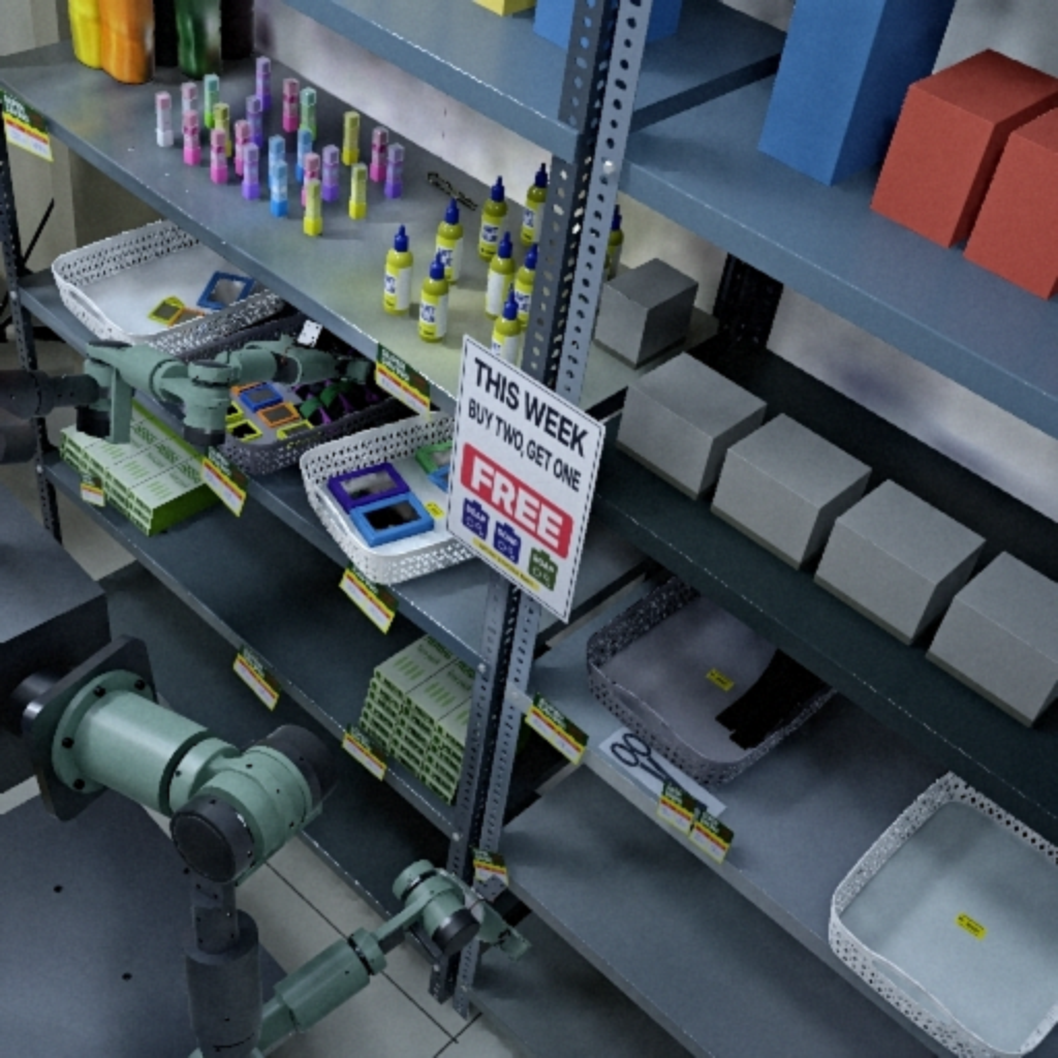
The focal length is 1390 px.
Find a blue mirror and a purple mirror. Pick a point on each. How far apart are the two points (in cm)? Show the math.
Blue mirror: pixel (391, 521), depth ≈ 199.6 cm
Purple mirror: pixel (362, 482), depth ≈ 205.4 cm
Offset in the image plane ≈ 7.6 cm
Depth offset = 205.4 - 199.6 = 5.8 cm
Distance = √(offset in the image plane² + depth offset²) = √(7.6² + 5.8²) = 9.6 cm
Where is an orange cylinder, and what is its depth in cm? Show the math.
Location: (131, 65)
Opposite edges: (101, 42), (154, 42)
Apparent size = 154 - 101 = 53 px
Real size ≈ 8.1 cm
Depth = focal length × real size / apparent size = 1390 × 8.1 / 53 = 212.4 cm
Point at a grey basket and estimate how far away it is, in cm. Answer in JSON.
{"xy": [707, 654], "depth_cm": 190.0}
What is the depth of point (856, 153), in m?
1.30
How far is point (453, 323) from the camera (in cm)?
173.0
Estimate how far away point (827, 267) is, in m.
1.19
